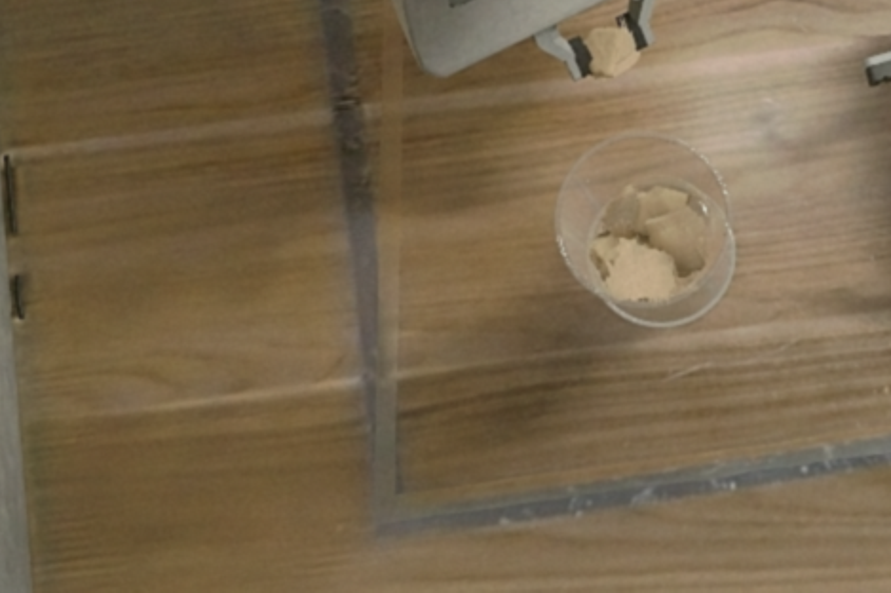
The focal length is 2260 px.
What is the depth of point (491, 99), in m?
1.462
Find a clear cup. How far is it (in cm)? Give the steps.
Location: (582, 194)
Edges: (554, 219), (732, 219)
Apparent size = 732 - 554 = 178 px
Physical size ≈ 9.4 cm
Distance from the camera = focal length * physical size / apparent size = 2260 * 9.4 / 178 = 119.3 cm
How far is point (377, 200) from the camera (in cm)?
145.2
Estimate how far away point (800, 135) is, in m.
1.451
